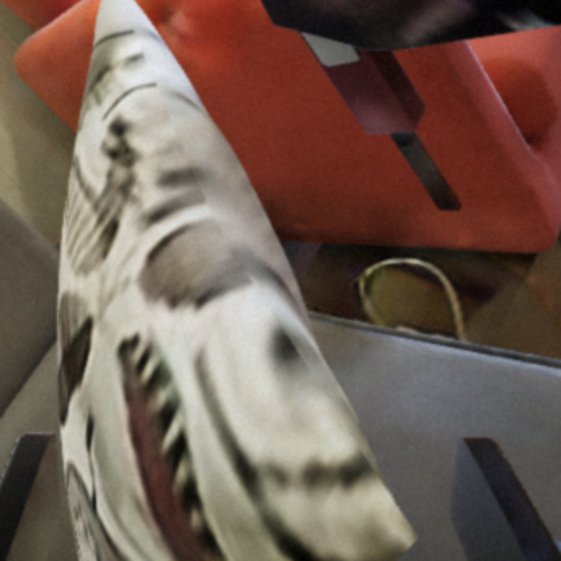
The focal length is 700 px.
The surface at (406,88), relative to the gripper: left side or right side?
Right!
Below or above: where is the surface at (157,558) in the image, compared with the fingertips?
In the image, the surface at (157,558) is below the fingertips.
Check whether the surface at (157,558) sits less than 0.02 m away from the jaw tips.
nope
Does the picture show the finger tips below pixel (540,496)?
Nope.
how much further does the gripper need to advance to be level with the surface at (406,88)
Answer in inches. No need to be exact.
The surface at (406,88) is 10 in ahead.
